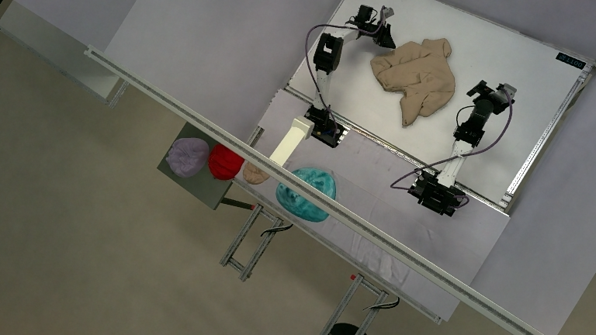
Would pixel (389, 77) be more than 3 meters from the camera in this shot? Yes or no? No
Give me the depth of pixel (440, 138). A rough figure will do. Answer in a sentence. Seen from the camera, pixel (440, 138) lies at a depth of 1.7 meters.
What's the depth of pixel (445, 224) in this frame? A rough figure will do. Answer in a sentence. From the look of it, pixel (445, 224) is 1.6 meters from the camera.
Pixel (81, 12) — depth? A rough figure will do. Answer in a sentence. The camera sees pixel (81, 12) at a depth of 1.8 meters.
Distance of pixel (281, 202) from the lens? A rough figure will do. Answer in a sentence. From the look of it, pixel (281, 202) is 1.8 meters from the camera.
Give me the range from the camera to pixel (421, 84). A rough figure will do. Answer in a sentence. Looking through the camera, pixel (421, 84) is about 1.7 meters away.
How far is pixel (440, 138) located from pixel (81, 12)? A rough figure will do. Answer in a sentence. The real-world distance between pixel (440, 138) and pixel (81, 12) is approximately 1.8 meters.
How far does pixel (379, 180) lie from the point of view of this shot? A rough figure will do. Answer in a sentence. Pixel (379, 180) is at a depth of 1.7 meters.
